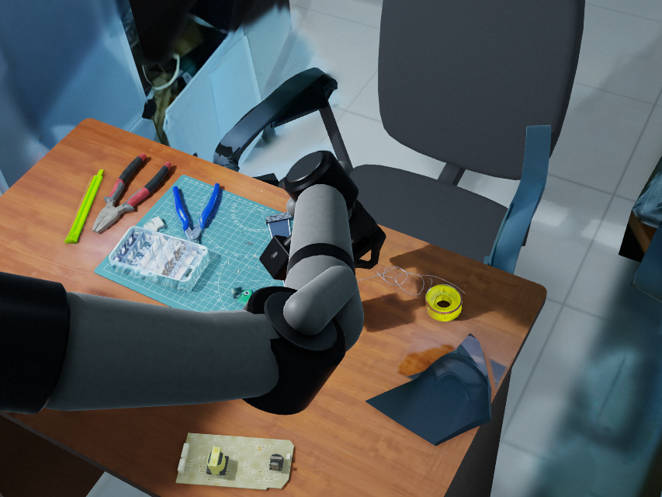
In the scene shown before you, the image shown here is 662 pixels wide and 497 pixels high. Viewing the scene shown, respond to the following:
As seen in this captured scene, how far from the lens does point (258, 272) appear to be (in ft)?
4.15

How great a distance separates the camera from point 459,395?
3.605 ft

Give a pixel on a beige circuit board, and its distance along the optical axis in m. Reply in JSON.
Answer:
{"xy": [206, 450], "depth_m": 1.087}

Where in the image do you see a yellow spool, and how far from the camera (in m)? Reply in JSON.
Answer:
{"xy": [441, 314], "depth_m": 1.181}

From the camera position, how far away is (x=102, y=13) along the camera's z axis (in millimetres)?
1812

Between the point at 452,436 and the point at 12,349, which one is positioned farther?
the point at 452,436

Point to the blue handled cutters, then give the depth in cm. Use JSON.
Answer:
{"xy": [191, 234], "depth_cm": 131.2}

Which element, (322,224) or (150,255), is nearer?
(322,224)

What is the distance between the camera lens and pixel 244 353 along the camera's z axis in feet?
2.13

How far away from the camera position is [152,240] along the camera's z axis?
131.1cm

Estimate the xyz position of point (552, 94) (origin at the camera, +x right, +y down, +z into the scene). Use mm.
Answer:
(399, -278, 1601)

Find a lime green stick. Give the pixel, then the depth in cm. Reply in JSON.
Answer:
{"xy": [84, 207], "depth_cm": 135.9}

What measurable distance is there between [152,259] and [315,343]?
650 mm

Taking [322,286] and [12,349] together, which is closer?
[12,349]

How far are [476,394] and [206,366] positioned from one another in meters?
0.55

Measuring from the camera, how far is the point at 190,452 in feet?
3.56

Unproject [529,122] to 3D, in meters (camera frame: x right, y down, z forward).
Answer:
(0.371, -0.235, 1.657)

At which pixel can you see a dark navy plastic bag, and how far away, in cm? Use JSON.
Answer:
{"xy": [439, 406], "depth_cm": 109.6}

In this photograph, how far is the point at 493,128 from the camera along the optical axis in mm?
1704

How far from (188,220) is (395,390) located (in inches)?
16.53

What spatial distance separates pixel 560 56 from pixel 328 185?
0.80 meters

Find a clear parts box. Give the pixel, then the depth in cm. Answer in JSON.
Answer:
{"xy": [147, 261], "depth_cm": 127.8}

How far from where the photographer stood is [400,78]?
1742 millimetres
